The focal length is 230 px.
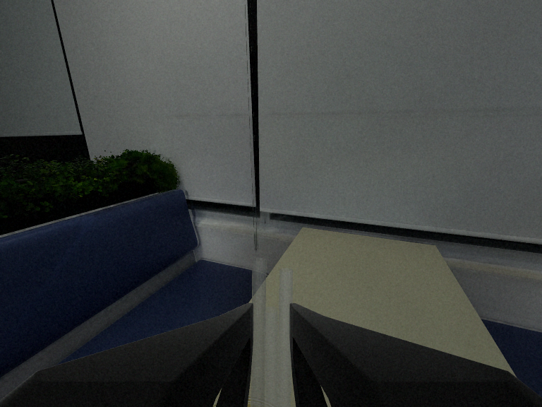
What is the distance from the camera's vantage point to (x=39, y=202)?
0.909 m

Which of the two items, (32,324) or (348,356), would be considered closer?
(348,356)

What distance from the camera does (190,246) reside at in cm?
144.5

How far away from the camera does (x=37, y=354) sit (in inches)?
32.48

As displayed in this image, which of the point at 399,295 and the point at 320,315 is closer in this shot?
the point at 320,315

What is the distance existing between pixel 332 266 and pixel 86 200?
1.124m

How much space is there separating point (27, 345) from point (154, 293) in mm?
489

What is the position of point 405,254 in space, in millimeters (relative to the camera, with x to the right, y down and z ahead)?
(547, 205, 941)

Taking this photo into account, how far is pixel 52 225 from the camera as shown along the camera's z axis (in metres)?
0.870

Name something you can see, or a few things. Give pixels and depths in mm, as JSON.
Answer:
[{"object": "translucent plastic straw", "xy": [273, 318], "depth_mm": 92}]

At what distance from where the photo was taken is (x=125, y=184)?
123.0 cm

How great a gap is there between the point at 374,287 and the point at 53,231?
1138 mm

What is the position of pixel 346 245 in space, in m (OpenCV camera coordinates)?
(0.332, 0.185, 1.021)

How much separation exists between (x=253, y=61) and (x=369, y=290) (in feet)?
4.025

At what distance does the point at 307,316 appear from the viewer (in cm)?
6.5

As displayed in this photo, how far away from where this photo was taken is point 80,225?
36.18 inches

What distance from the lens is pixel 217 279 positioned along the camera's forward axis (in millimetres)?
1310

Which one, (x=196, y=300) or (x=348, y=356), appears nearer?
(x=348, y=356)
